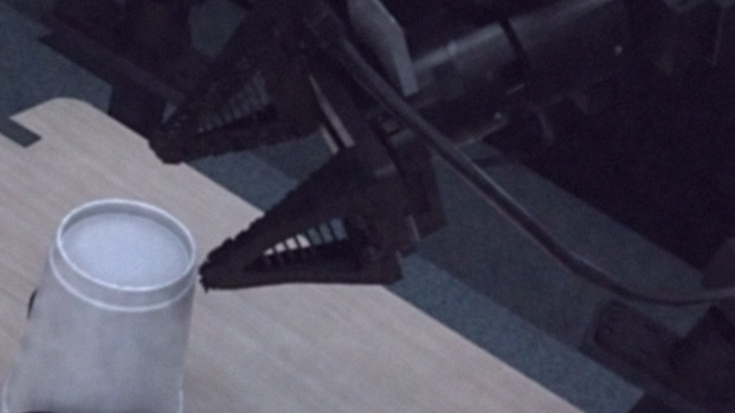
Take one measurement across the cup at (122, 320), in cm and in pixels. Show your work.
True size ~ 6.9 cm
Endpoints: (30, 311), (189, 327)
Size in the image = sqrt((189 - 30)**2 + (327 - 311)**2) = 160 px
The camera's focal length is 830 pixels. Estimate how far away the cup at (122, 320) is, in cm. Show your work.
Distance from the camera = focal length * true size / size in the image = 830 * 6.9 / 160 = 35.8 cm
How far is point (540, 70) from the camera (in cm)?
34.5
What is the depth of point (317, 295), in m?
0.688
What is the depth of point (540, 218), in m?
2.196
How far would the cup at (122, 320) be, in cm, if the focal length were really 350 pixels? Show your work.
Distance from the camera = focal length * true size / size in the image = 350 * 6.9 / 160 = 15.1 cm
